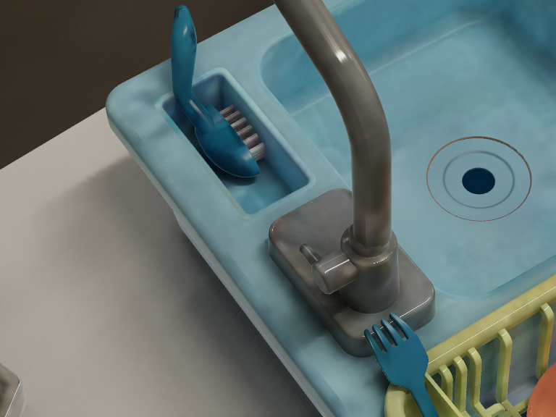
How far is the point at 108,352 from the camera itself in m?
0.906

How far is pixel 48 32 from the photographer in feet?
6.343

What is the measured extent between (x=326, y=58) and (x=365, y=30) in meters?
0.267

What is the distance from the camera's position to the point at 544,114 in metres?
0.941

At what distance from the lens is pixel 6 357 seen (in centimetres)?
90.7

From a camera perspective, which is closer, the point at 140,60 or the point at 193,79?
the point at 193,79

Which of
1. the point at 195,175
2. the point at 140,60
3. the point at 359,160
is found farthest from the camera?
the point at 140,60

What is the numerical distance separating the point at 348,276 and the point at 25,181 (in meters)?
0.292

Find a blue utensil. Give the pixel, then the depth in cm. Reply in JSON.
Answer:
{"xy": [216, 138], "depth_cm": 88.2}

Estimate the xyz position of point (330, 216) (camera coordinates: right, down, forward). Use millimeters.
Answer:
(26, 4, 813)

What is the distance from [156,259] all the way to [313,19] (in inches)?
11.43

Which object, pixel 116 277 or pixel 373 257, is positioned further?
pixel 116 277

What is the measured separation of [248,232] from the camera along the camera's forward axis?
0.830 metres

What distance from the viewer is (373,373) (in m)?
0.779

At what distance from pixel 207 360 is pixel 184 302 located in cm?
3.9

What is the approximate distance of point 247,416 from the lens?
2.884 feet

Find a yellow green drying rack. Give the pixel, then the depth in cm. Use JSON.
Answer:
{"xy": [510, 314], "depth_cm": 78.6}

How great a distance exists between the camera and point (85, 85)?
188.3 centimetres

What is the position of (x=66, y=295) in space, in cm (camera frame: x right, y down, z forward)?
(-11.8, 4.8, 92.9)

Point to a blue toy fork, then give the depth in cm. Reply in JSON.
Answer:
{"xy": [410, 359], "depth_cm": 76.5}
